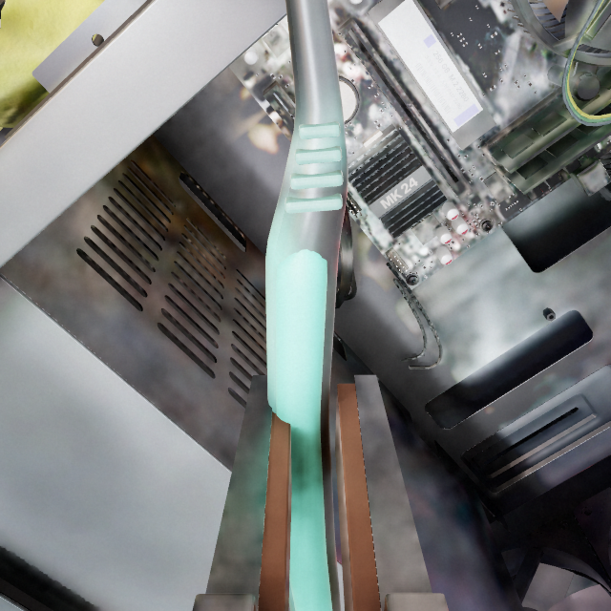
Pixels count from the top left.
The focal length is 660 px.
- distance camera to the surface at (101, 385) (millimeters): 167
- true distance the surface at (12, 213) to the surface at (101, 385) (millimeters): 53
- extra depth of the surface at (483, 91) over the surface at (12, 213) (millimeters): 170
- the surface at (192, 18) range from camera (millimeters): 116
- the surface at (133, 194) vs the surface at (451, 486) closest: surface at (133, 194)
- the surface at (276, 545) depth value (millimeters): 81
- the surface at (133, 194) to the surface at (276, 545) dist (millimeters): 191
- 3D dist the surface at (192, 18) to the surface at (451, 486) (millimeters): 317
